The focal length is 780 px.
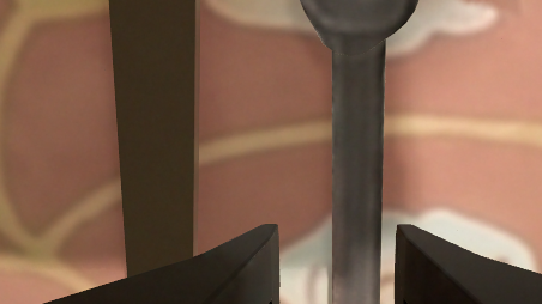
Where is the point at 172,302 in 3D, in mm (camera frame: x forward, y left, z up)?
(71, 9, -13)

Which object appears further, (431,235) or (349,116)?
(349,116)

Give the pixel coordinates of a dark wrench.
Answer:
(375, 20)

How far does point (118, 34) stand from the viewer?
13.9cm

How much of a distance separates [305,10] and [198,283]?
0.069m

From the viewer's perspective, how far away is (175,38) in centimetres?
13.8

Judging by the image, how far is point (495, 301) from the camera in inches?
2.74

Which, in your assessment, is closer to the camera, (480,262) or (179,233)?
(480,262)

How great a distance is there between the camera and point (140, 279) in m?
0.082

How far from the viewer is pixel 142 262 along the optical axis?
0.513 ft

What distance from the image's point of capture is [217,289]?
77mm

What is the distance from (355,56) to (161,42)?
0.035 m

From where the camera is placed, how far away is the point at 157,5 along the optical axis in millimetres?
136

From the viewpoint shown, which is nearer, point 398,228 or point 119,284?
point 119,284

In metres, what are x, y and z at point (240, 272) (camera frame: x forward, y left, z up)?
(0.088, 0.003, -0.013)

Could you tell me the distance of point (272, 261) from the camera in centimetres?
11.7

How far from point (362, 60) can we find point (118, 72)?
1.74 inches
